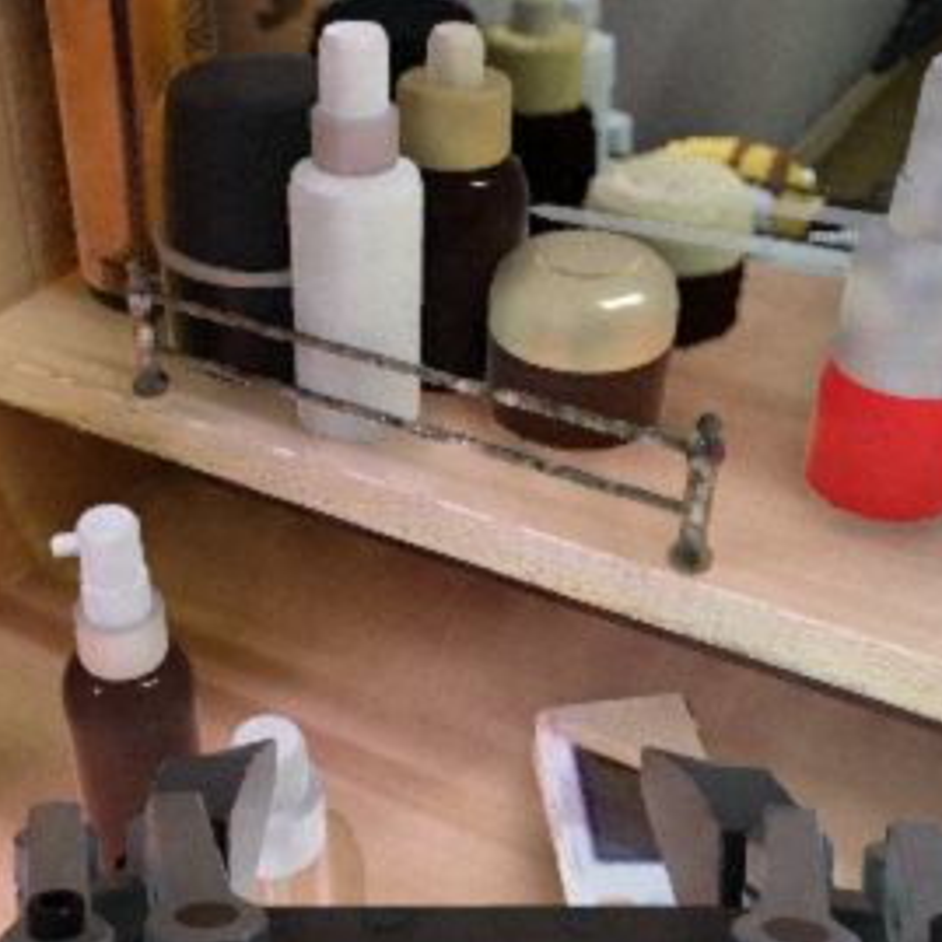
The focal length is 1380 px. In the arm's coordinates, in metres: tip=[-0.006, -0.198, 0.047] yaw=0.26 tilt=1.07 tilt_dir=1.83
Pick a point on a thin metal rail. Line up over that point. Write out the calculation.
Thin metal rail: pixel (698, 481)
Where the gripper would land: below the image
Error right in the image ≈ 0.057 m
Error up in the image ≈ 0.094 m
Image right, in the arm's axes = (cos(yaw), sin(yaw)) = (cos(0.26), sin(0.26)) = (0.966, 0.257)
Image up, in the arm's axes = (-sin(yaw), cos(yaw)) = (-0.257, 0.966)
Move = error right × image right + error up × image up = 0.057 × (0.966, 0.257) + 0.094 × (-0.257, 0.966) = (0.031, 0.105) m
Goal = tip + move = (-0.006, -0.198) + (0.031, 0.105) = (0.025, -0.093) m
Distance to move = √(0.031² + 0.105²) = 0.109 m
Lined up already (within 0.02 m)? 0.109 ≥ 0.02, so no
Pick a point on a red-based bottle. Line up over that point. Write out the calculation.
Red-based bottle: pixel (926, 253)
Where the gripper would land: below the image
Error right in the image ≈ 0.106 m
Error up in the image ≈ 0.118 m
Image right, in the arm's axes = (cos(yaw), sin(yaw)) = (cos(0.26), sin(0.26)) = (0.966, 0.257)
Image up, in the arm's axes = (-sin(yaw), cos(yaw)) = (-0.257, 0.966)
Move = error right × image right + error up × image up = 0.106 × (0.966, 0.257) + 0.118 × (-0.257, 0.966) = (0.072, 0.141) m
Goal = tip + move = (-0.006, -0.198) + (0.072, 0.141) = (0.066, -0.057) m
Distance to move = √(0.072² + 0.141²) = 0.158 m
Lined up already (within 0.02 m)? 0.158 ≥ 0.02, so no
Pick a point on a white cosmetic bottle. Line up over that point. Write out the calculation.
White cosmetic bottle: pixel (376, 229)
Where the gripper would land: below the image
Error right in the image ≈ -0.018 m
Error up in the image ≈ 0.146 m
Image right, in the arm's axes = (cos(yaw), sin(yaw)) = (cos(0.26), sin(0.26)) = (0.966, 0.257)
Image up, in the arm's axes = (-sin(yaw), cos(yaw)) = (-0.257, 0.966)
Move = error right × image right + error up × image up = -0.018 × (0.966, 0.257) + 0.146 × (-0.257, 0.966) = (-0.055, 0.136) m
Goal = tip + move = (-0.006, -0.198) + (-0.055, 0.136) = (-0.061, -0.062) m
Distance to move = √((-0.055)² + 0.136²) = 0.147 m
Lined up already (within 0.02 m)? 0.147 ≥ 0.02, so no
